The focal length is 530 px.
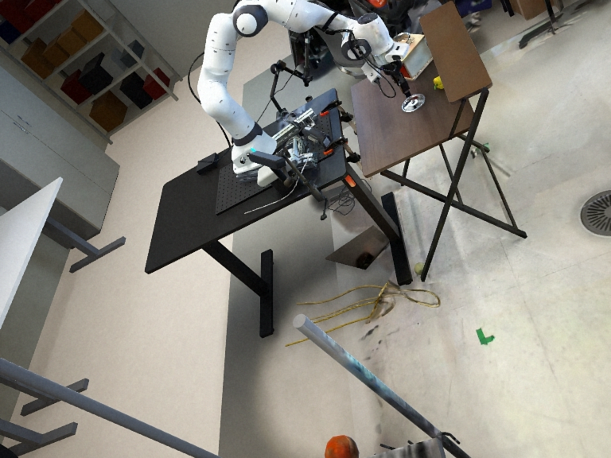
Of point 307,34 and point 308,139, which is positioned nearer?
point 308,139

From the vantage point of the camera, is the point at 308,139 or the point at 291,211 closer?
the point at 308,139

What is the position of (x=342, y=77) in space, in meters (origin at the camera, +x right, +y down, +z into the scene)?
(0.279, -1.143, 3.961)

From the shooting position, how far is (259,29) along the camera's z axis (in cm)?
180.9

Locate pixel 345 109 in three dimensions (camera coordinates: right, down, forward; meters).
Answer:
(0.282, -0.840, 3.685)

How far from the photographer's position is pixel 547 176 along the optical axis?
241.4 centimetres

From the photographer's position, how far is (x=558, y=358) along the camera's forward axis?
1.929 metres

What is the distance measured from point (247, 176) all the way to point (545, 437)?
1498mm

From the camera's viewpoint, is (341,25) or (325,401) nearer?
(341,25)

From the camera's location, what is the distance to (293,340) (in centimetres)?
270.6

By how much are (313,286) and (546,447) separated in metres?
1.389

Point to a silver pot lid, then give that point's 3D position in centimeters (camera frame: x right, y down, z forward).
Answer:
(417, 98), at (44.7, -52.4, 210.1)

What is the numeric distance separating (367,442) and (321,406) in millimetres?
301

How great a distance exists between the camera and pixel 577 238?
7.081ft

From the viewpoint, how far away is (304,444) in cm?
231.7

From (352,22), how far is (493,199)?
1.114 meters

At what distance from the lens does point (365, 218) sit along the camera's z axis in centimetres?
293.4

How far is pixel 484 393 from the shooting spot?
2.006 m
